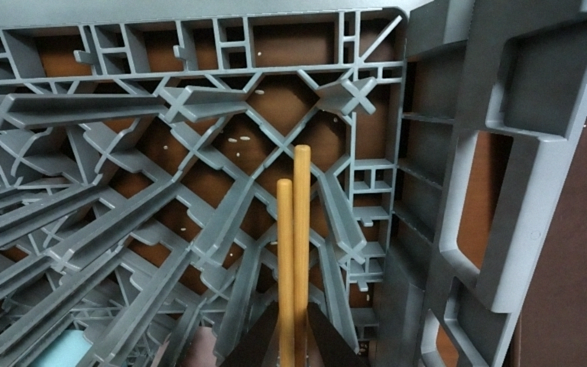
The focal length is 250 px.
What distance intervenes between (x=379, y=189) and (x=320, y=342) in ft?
0.342

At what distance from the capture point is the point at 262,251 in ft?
0.613

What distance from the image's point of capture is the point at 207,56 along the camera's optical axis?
15.3 centimetres

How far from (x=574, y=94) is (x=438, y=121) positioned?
52 mm

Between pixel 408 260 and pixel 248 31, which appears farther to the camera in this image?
pixel 408 260

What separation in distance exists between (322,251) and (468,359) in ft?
0.293

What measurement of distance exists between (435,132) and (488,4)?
60 mm

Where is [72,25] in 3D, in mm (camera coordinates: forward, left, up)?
(132, 119, 85)

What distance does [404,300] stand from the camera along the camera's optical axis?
0.151 m

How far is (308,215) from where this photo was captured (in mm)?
96

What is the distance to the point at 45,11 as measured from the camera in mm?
130

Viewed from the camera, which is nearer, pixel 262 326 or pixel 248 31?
pixel 262 326

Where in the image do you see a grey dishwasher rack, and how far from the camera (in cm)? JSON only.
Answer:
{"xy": [517, 68], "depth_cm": 8.2}

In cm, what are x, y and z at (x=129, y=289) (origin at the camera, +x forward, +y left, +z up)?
(19.7, 13.2, -8.5)

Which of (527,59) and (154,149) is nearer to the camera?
(527,59)

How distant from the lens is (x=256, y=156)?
173 millimetres

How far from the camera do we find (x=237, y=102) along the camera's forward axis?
0.447ft

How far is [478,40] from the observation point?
0.091 m
